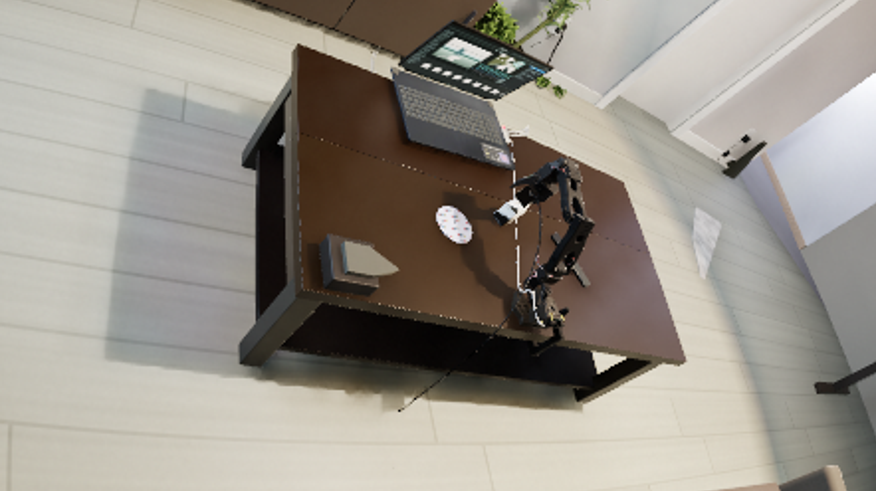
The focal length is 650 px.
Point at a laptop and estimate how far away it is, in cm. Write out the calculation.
Position in the image: (427, 125)
Opposite edges: (441, 150), (485, 33)
Span in pixels = sqrt((485 - 441)^2 + (150 - 33)^2) = 125 px
Physical span ≈ 31.5 cm
Depth = focal length * physical span / span in pixels = 650 * 31.5 / 125 = 163.8 cm
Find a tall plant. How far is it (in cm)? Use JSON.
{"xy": [565, 6], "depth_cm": 260.7}
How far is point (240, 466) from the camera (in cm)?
129.7
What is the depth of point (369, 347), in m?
1.568
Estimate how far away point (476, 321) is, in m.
1.387
